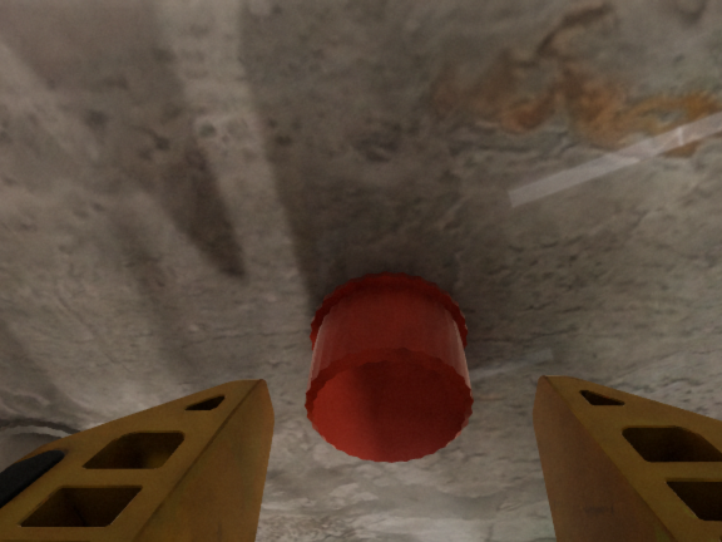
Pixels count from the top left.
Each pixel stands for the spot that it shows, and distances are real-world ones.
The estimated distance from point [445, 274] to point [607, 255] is 3.0 cm.
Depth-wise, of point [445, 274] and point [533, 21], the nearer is point [533, 21].
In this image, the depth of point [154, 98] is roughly 7.7 cm.
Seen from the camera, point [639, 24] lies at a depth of 6.8 cm.
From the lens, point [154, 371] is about 11.2 cm away.
